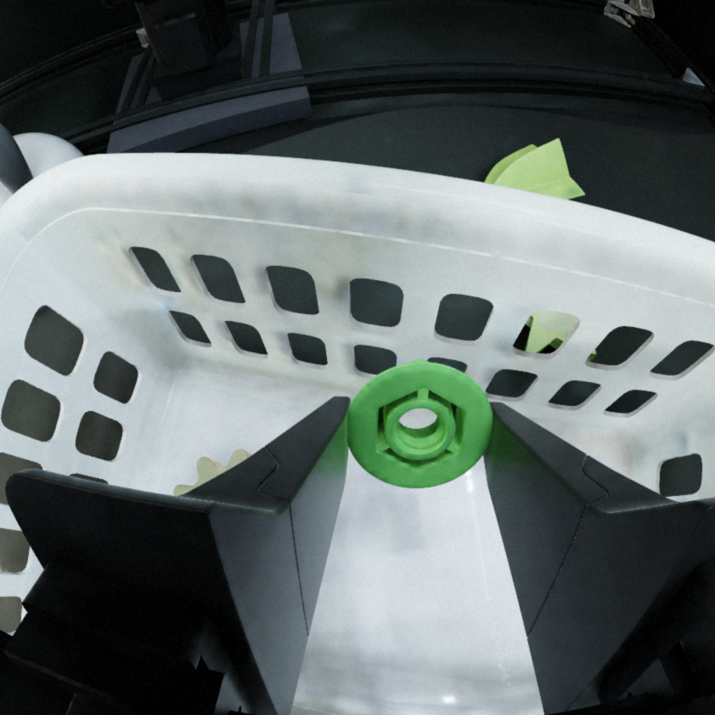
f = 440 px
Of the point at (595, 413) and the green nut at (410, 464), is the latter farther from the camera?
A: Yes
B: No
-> B
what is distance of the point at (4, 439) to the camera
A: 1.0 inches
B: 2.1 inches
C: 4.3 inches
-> C
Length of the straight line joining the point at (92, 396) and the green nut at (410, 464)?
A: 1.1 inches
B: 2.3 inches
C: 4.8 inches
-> C
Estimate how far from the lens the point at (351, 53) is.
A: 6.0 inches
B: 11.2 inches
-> B
